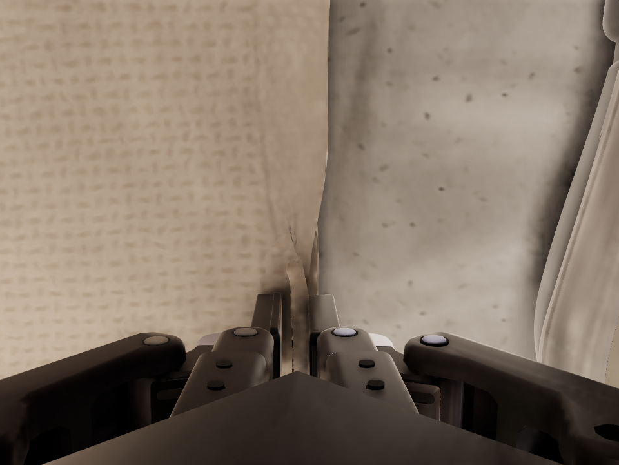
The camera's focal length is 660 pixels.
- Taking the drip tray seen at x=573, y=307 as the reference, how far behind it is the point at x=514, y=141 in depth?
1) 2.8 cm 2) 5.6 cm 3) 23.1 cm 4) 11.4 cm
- 1) 2.8 cm
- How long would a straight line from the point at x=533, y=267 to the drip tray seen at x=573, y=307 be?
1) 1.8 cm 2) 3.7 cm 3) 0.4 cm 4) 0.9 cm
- 2) 3.7 cm
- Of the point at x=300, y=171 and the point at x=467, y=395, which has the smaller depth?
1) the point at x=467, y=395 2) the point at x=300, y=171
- 1) the point at x=467, y=395
